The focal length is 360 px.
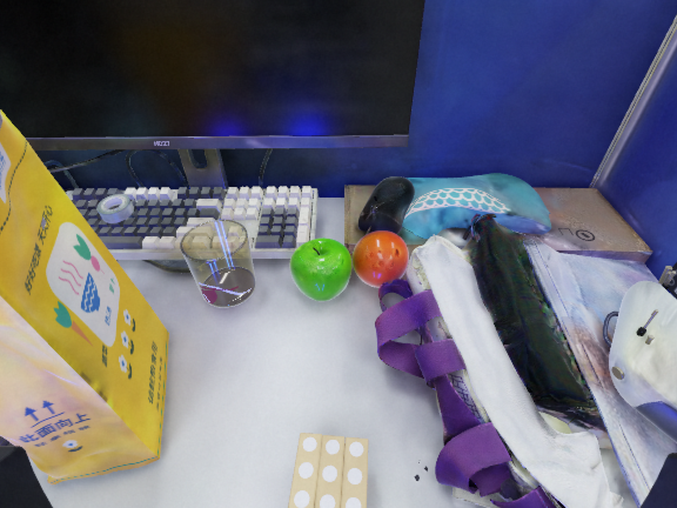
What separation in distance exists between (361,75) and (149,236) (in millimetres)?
363

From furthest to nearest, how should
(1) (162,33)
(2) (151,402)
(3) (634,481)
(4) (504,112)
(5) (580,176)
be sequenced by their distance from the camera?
1. (5) (580,176)
2. (4) (504,112)
3. (1) (162,33)
4. (2) (151,402)
5. (3) (634,481)

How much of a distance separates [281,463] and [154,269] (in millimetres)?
338

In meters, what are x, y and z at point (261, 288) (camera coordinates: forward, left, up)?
(0.504, 0.106, -0.048)

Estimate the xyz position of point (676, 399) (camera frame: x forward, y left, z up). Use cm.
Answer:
(27.5, -26.0, -11.2)

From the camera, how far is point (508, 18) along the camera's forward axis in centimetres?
47.3

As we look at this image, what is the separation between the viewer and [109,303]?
0.32 meters

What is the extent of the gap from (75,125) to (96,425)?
348 millimetres

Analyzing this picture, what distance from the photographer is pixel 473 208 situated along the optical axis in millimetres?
521

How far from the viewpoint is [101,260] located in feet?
1.08

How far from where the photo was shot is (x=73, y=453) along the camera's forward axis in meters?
0.29

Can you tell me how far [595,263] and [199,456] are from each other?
51.3cm

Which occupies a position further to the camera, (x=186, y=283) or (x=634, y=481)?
(x=186, y=283)

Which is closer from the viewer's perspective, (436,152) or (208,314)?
(208,314)

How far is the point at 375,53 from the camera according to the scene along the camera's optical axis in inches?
15.19

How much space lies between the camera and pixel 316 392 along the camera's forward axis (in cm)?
39.0

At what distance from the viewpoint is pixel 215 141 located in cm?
45.0
